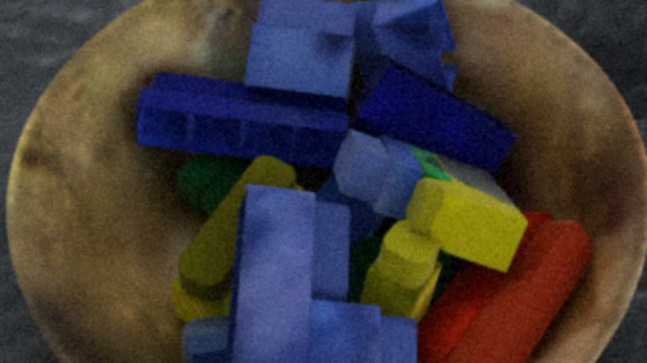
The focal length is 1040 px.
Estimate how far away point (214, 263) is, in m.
0.57
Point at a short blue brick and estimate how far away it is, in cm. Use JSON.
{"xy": [378, 32], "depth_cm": 64.9}
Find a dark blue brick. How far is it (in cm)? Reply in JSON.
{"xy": [441, 113], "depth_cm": 64.4}
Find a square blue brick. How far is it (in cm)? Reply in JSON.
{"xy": [295, 46], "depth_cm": 63.6}
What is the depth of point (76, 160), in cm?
61.1
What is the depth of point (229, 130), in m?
0.65
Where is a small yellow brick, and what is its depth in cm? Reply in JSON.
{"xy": [409, 254], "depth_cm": 55.0}
